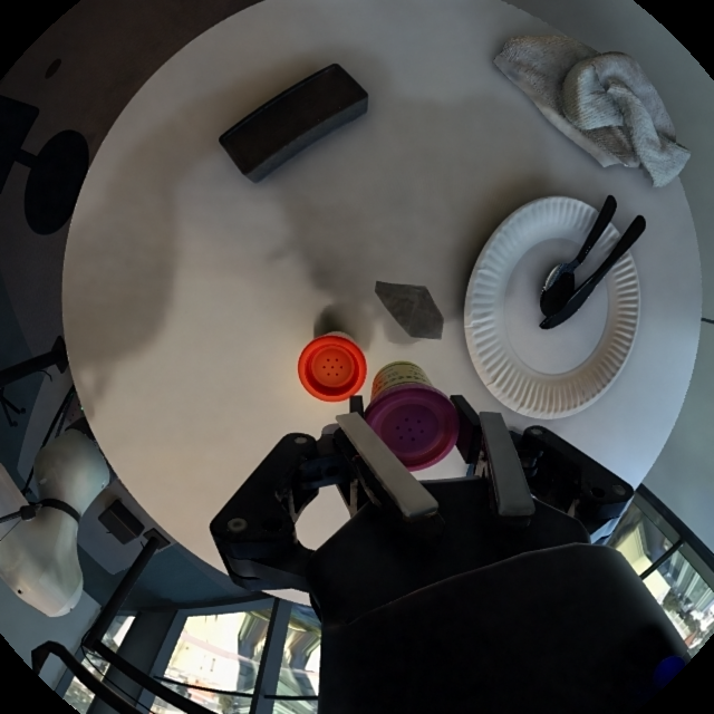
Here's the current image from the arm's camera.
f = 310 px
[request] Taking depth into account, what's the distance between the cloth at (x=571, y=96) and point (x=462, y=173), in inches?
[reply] About 6.3 inches.
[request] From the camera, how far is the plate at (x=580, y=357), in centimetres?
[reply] About 27.7 centimetres.
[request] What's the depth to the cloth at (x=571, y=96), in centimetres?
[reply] About 17.6 centimetres.
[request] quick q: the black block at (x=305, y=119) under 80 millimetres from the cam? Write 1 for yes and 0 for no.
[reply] 0
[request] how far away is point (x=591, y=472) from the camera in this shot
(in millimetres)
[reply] About 85 millimetres.
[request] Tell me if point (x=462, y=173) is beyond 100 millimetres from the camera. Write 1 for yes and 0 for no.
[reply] 1
